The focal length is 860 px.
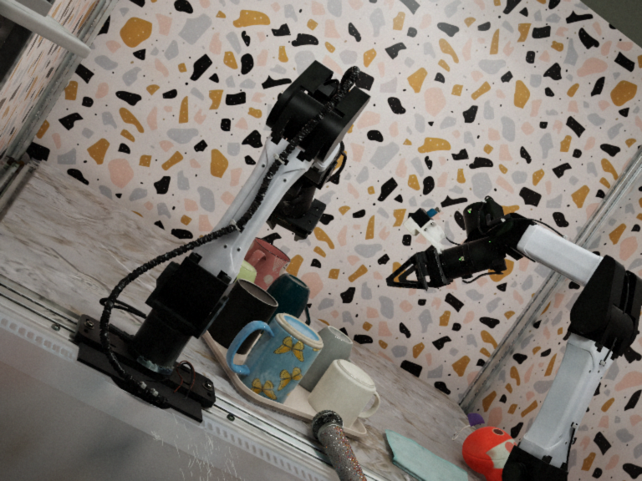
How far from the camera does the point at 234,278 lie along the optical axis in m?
1.125

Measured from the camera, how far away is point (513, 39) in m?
1.933

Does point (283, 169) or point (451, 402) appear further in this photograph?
point (451, 402)

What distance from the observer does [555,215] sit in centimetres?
206.4

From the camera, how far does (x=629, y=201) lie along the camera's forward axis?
2051mm

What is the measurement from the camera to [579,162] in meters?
2.040

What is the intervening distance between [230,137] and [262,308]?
1.972 ft

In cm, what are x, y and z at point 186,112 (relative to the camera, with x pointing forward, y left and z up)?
(182.7, 28.4, 27.2)

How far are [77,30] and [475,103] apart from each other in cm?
87.4

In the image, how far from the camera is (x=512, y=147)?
2.000 meters

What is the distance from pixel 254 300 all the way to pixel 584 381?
1.701ft

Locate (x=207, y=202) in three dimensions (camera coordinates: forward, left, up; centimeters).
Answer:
(189.1, 24.8, 8.3)

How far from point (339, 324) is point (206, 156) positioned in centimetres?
50.8

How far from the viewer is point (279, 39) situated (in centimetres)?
182.4

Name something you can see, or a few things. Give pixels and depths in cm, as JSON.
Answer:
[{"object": "light teal cloth", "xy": [414, 466], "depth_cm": 139.7}, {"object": "white mug", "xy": [347, 383], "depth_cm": 135.1}, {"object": "blue mug", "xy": [297, 344], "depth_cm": 124.7}, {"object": "glittery microphone", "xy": [348, 466], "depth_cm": 116.0}]

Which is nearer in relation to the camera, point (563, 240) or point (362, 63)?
point (563, 240)

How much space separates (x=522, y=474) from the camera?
127.4 cm

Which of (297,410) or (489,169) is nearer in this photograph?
(297,410)
